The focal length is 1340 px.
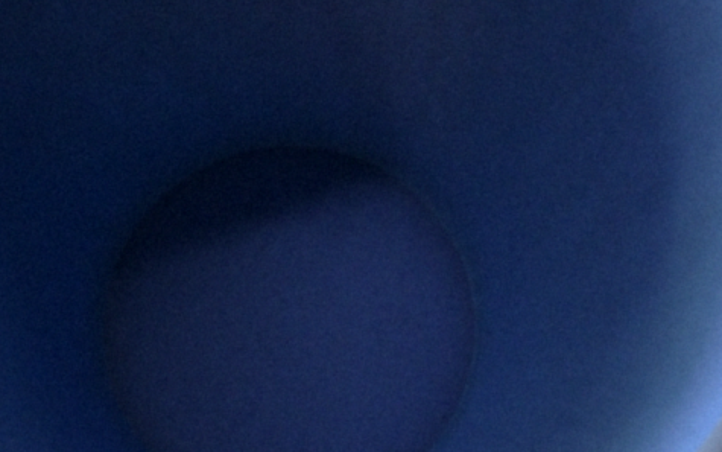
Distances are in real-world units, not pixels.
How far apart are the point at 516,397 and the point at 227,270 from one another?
2.01 inches

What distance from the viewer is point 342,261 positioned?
0.182 m

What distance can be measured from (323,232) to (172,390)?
0.097 ft

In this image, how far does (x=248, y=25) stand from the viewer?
0.516ft

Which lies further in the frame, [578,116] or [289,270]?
[289,270]

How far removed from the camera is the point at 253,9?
154 mm

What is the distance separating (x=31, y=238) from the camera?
0.157 m

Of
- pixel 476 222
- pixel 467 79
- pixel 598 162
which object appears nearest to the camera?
pixel 598 162

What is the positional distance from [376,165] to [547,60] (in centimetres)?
5.5

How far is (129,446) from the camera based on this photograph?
17.3cm

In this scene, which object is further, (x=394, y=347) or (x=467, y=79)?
(x=394, y=347)

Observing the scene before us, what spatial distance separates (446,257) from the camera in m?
0.182

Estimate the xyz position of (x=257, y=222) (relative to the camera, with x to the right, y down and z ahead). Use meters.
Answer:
(-0.014, 0.000, 0.183)

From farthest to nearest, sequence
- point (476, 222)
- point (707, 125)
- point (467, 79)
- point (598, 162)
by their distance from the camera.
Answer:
point (476, 222), point (467, 79), point (598, 162), point (707, 125)

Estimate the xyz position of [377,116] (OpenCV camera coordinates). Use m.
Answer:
(0.002, -0.014, 0.174)

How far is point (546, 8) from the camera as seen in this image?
128 millimetres

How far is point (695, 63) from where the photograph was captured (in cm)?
10.5

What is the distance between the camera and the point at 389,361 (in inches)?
7.03

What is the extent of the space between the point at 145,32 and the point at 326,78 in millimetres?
26

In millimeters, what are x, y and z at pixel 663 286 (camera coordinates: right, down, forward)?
(24, 5, 108)

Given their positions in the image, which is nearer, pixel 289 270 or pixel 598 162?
pixel 598 162

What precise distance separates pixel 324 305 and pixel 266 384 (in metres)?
0.013
